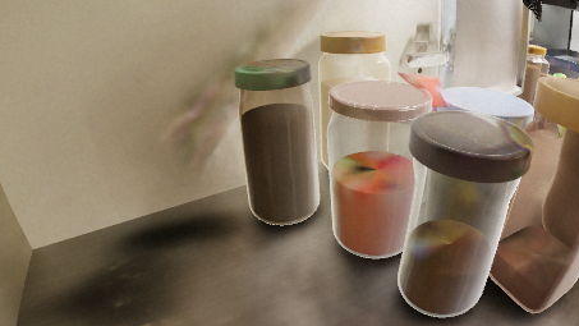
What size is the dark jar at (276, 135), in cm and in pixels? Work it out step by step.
True size ≈ 13.3 cm
Edges: (271, 59), (282, 224)
Apparent size = √((282 - 271)² + (224 - 59)²) = 165 px
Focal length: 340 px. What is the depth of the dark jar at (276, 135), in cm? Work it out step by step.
Distance from the camera = focal length × true size / apparent size = 340 × 13.3 / 165 = 27.4 cm
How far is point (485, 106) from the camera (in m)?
0.201
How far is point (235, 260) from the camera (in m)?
0.244
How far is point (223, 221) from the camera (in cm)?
28.8
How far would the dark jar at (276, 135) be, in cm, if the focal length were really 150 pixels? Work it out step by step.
Distance from the camera = focal length × true size / apparent size = 150 × 13.3 / 165 = 12.1 cm
